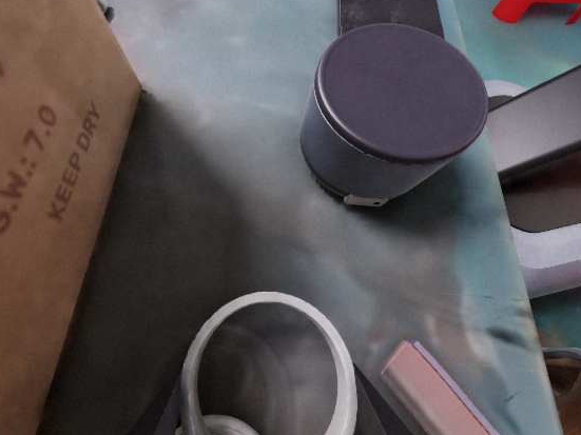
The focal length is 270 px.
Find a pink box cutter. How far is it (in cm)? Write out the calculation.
Location: (424, 398)
Edge pixels: (417, 420), (457, 385)
Apparent size = √((457 − 417)² + (420 − 385)²) = 53 px
True size ≈ 2.3 cm
Distance = focal length × true size ÷ apparent size = 270 × 2.3 ÷ 53 = 11.7 cm
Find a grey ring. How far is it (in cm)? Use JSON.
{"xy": [348, 409], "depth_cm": 8.5}
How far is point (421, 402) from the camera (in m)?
0.114
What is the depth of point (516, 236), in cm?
49.4
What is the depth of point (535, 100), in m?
0.462
